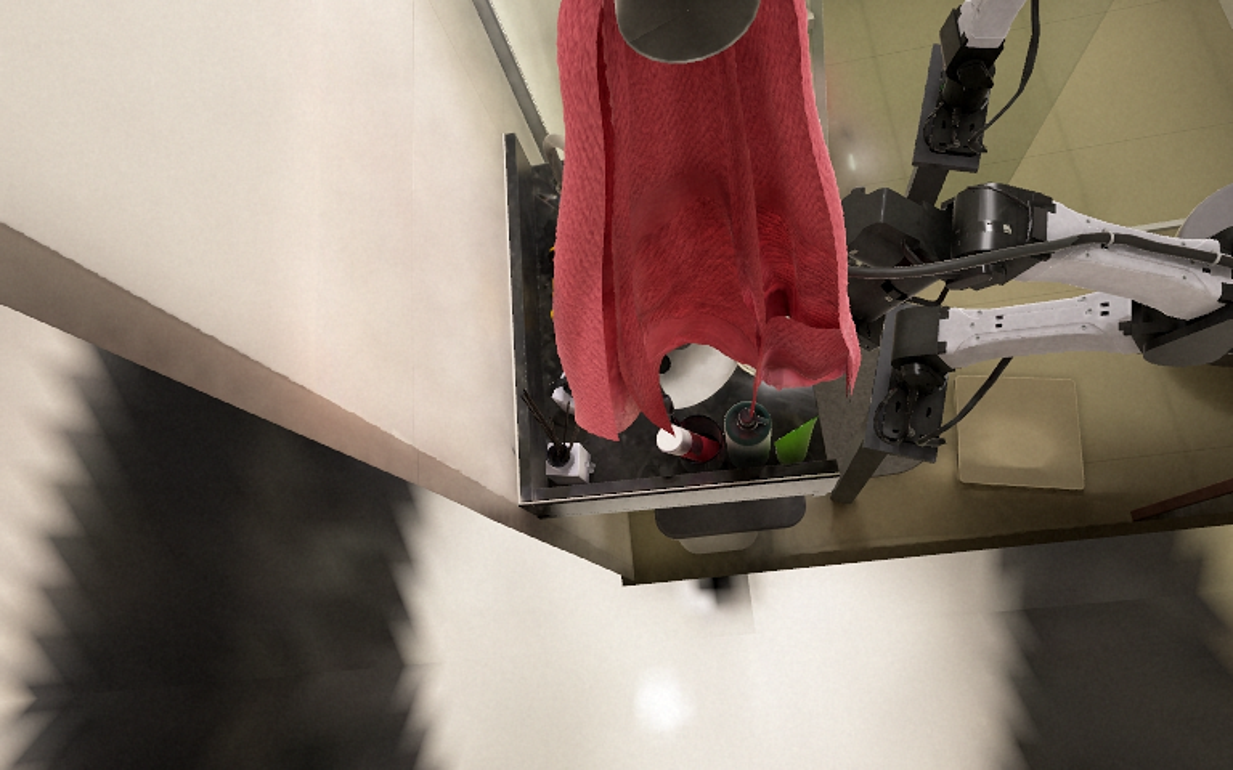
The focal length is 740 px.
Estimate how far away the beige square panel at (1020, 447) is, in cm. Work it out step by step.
Real span ≈ 27.9 cm
Edge pixels: (1020, 377), (1020, 487)
Apparent span = 487 − 377 = 110 px
Distance = focal length × real span ÷ apparent span = 740 × 27.9 ÷ 110 = 187.7 cm
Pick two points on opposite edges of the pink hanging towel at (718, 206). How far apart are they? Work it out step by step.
Real span ≈ 13.7 cm
Edge pixels: (557, 226), (837, 192)
Apparent span = √((837 − 557)² + (226 − 192)²) = 282 px
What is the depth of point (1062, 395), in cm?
183.8
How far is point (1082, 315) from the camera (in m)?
0.785
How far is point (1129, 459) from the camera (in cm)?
178.7
